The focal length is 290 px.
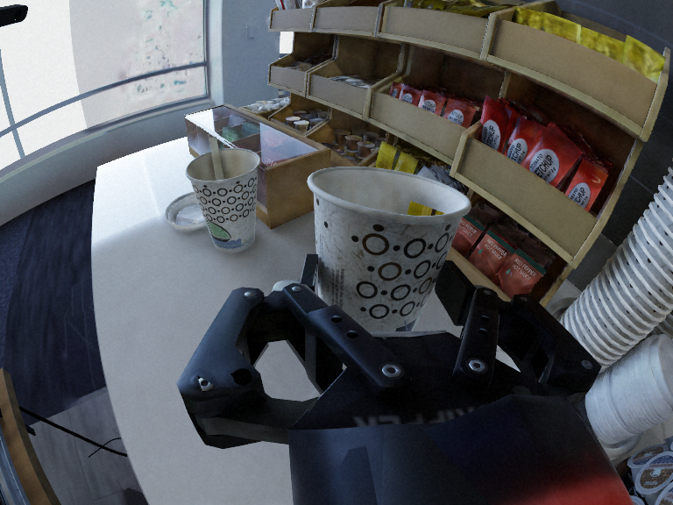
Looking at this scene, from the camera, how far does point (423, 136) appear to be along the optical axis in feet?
1.08

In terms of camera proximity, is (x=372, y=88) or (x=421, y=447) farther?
(x=372, y=88)

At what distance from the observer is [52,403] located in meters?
0.73

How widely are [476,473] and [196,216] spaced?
1.455 feet

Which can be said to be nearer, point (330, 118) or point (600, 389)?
point (600, 389)

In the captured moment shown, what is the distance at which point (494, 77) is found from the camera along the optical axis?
0.34 metres

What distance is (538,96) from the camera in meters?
0.28

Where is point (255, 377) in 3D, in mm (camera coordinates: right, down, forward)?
(-22, 33, 70)

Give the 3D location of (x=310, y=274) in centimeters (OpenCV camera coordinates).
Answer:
(-1.2, 1.0, 13.4)

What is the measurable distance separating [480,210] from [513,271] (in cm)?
9.3

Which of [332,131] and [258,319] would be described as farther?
[332,131]

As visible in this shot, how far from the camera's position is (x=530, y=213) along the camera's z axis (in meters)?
0.23

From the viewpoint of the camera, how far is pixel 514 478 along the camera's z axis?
1.00 inches

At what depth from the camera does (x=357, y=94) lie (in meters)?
0.39

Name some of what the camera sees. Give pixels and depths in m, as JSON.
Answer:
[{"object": "paper cup", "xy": [233, 224], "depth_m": 0.322}]

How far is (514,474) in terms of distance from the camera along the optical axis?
0.085 feet

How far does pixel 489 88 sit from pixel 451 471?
1.567ft

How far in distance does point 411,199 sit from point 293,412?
0.15 m
